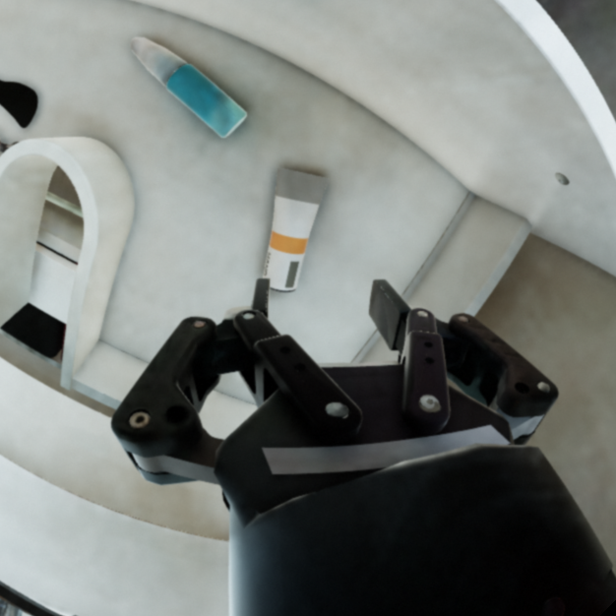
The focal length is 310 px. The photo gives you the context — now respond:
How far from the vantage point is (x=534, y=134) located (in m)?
0.100

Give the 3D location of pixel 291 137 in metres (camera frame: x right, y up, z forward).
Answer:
(-0.011, 0.135, 0.222)

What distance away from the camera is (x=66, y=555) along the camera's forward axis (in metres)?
0.082

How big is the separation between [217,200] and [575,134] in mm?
243

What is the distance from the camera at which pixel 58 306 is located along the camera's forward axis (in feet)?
0.967

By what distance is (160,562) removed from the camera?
0.111 m

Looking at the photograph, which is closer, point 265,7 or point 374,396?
point 374,396

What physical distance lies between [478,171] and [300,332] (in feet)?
0.718

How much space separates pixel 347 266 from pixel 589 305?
0.217 m

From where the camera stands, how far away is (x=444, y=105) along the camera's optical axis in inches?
5.35

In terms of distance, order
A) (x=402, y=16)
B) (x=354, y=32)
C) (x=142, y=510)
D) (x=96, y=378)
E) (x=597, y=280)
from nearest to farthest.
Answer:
(x=402, y=16) < (x=354, y=32) < (x=142, y=510) < (x=597, y=280) < (x=96, y=378)

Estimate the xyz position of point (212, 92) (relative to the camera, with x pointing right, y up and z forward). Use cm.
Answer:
(-6.6, 15.1, 17.5)

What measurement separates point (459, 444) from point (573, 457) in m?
0.178

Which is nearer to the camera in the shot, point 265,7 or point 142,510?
point 265,7

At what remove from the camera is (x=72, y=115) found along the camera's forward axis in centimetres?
17.6

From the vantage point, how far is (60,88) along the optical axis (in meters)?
0.160

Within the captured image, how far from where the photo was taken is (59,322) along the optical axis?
429 millimetres
